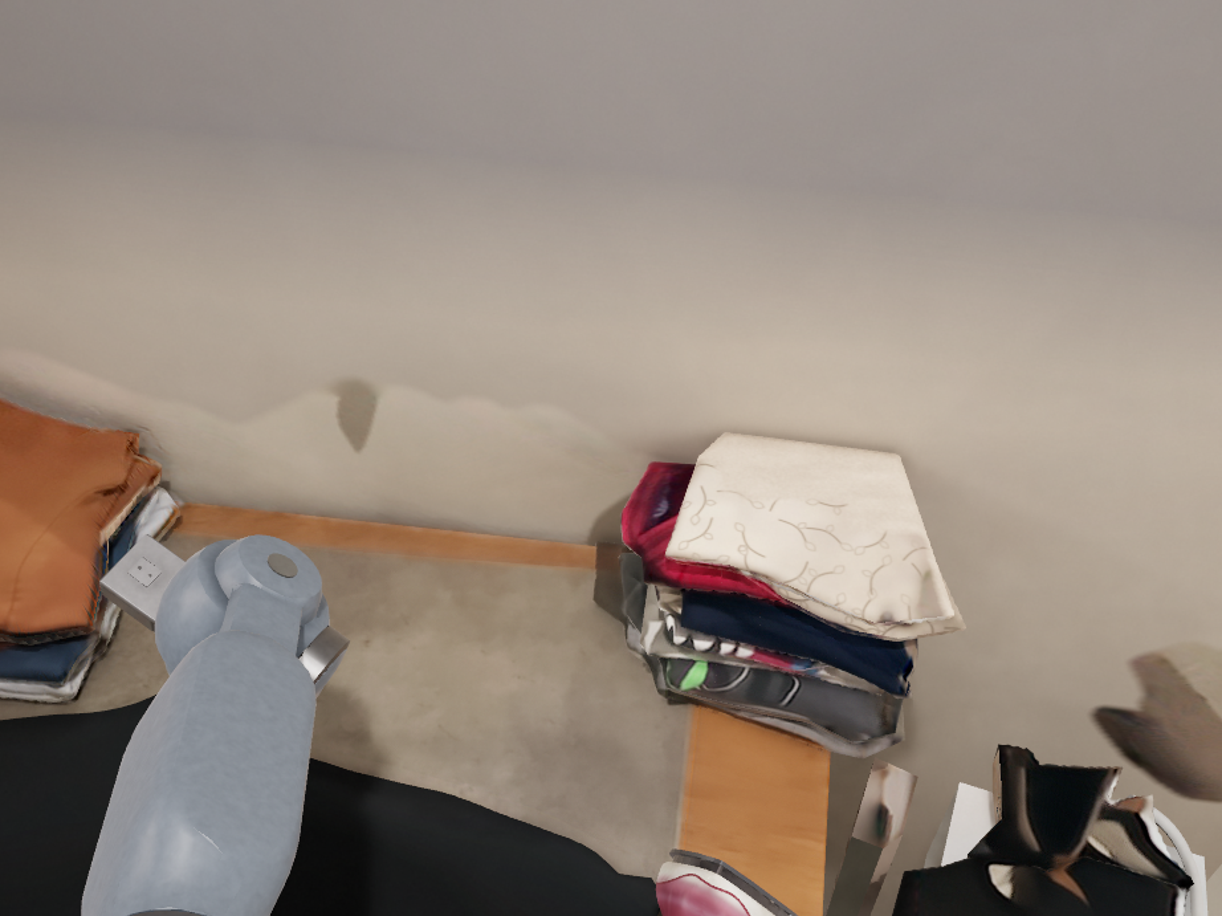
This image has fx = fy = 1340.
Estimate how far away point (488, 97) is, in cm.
85.2
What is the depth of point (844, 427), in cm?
105.7
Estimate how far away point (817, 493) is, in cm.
103.8
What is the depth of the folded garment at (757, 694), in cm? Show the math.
True size: about 19.0 cm
Opposite edges: (664, 676), (897, 722)
Size in pixels = sqrt((897 - 664)^2 + (722 - 676)^2) = 237 px
Distance from the camera = focal length * true size / size in pixels = 1340 * 19.0 / 237 = 107.4 cm
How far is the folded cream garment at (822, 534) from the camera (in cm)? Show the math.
True size: about 19.4 cm
Opposite edges: (679, 511), (932, 553)
Size in pixels = sqrt((932 - 679)^2 + (553 - 511)^2) = 256 px
Distance from the camera = focal length * true size / size in pixels = 1340 * 19.4 / 256 = 101.5 cm
